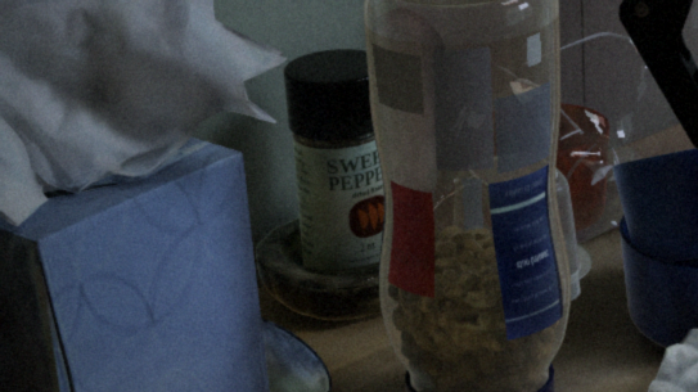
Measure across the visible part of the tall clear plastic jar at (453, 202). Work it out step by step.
True size ≈ 7.2 cm
Edge pixels: (384, 205), (556, 198)
Apparent size = sqrt((556 - 384)^2 + (205 - 198)^2) = 172 px
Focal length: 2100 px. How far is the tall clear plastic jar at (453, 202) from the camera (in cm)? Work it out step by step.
Distance = focal length * true size / apparent size = 2100 * 7.2 / 172 = 87.9 cm
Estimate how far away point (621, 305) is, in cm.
102.4
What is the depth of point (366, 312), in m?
1.02
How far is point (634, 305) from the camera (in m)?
0.98
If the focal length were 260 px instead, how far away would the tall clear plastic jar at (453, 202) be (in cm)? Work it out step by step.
Distance = focal length * true size / apparent size = 260 * 7.2 / 172 = 10.9 cm
